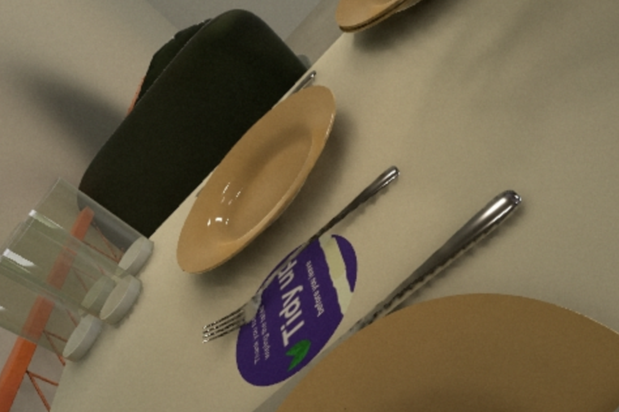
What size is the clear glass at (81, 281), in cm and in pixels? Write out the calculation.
True span ~ 16.1 cm
Edge pixels: (15, 237), (129, 312)
Span in pixels = sqrt((129 - 15)**2 + (312 - 237)**2) = 136 px
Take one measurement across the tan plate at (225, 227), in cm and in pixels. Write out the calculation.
True span ~ 21.8 cm
Edge pixels: (184, 271), (330, 89)
Span in pixels = sqrt((330 - 184)**2 + (271 - 89)**2) = 233 px
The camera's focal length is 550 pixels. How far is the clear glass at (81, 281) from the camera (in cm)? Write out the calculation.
Depth = focal length * true span / span in pixels = 550 * 16.1 / 136 = 65.1 cm
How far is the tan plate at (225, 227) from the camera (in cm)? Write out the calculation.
Depth = focal length * true span / span in pixels = 550 * 21.8 / 233 = 51.5 cm
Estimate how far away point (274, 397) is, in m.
0.334
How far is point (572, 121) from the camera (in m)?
0.291
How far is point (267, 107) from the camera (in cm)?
132.7
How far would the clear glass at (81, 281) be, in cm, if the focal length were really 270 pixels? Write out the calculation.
Depth = focal length * true span / span in pixels = 270 * 16.1 / 136 = 32.0 cm
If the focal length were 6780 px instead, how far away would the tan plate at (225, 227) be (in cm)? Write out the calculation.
Depth = focal length * true span / span in pixels = 6780 * 21.8 / 233 = 634.4 cm
